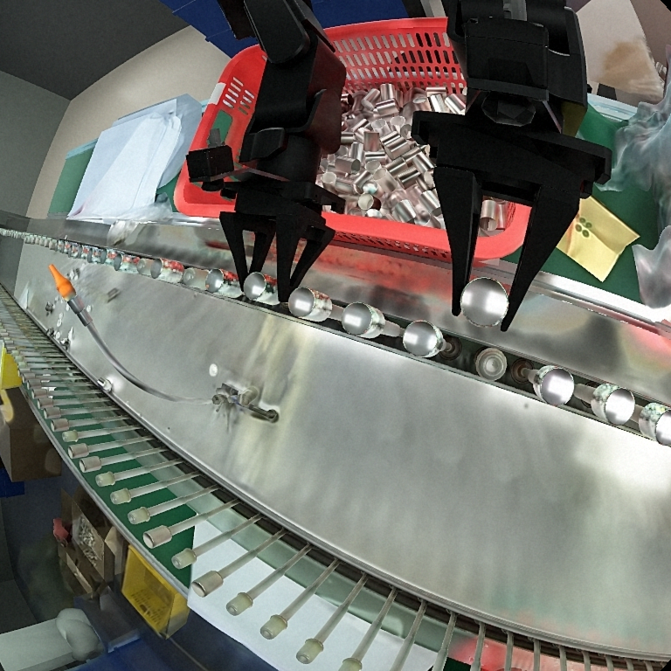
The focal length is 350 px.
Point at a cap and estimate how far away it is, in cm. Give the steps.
Pixel: (426, 334)
Edges: (422, 320), (422, 357)
Apparent size = 357 - 320 = 37 px
Real size ~ 2.5 cm
Depth = focal length * real size / apparent size = 350 * 2.5 / 37 = 23.6 cm
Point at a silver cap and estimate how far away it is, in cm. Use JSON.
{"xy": [484, 313], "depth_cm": 15.1}
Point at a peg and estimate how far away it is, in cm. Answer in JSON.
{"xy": [281, 624], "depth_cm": 30.3}
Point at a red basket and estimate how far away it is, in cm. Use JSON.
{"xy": [390, 26], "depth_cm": 34.1}
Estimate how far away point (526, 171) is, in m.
0.115
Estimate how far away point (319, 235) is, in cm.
29.5
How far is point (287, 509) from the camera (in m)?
0.513
